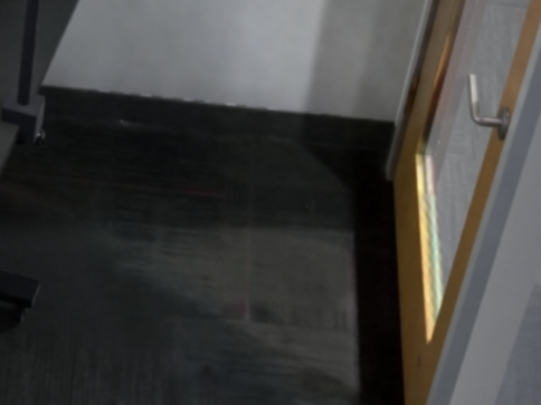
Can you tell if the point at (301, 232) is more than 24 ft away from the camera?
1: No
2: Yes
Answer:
1
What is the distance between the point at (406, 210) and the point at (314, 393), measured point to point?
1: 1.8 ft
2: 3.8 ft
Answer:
1
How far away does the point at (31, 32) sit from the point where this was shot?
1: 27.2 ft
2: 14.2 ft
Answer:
2
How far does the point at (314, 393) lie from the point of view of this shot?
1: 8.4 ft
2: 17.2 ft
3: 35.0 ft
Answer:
2
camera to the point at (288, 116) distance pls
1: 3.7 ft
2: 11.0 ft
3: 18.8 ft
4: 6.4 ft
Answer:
3
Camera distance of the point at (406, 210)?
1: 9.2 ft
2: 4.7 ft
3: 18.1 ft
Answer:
3
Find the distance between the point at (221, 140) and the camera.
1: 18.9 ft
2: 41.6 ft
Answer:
1
